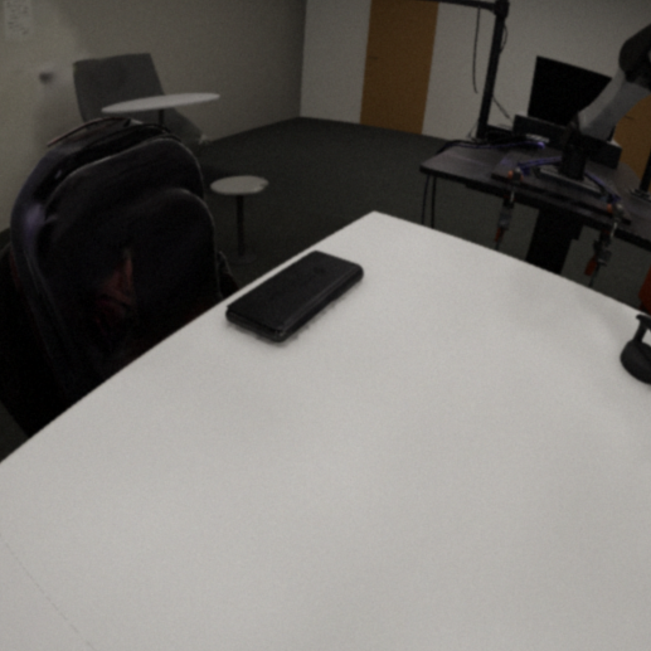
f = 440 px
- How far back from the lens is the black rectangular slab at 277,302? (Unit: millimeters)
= 493
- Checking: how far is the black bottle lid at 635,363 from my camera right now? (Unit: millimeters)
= 453
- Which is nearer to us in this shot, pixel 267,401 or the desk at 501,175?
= pixel 267,401
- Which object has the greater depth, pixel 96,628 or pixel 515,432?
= pixel 515,432
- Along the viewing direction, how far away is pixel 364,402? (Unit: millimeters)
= 402
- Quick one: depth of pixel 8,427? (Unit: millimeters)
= 1193
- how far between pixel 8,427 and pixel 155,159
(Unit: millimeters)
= 1251
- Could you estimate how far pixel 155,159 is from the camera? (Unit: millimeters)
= 480
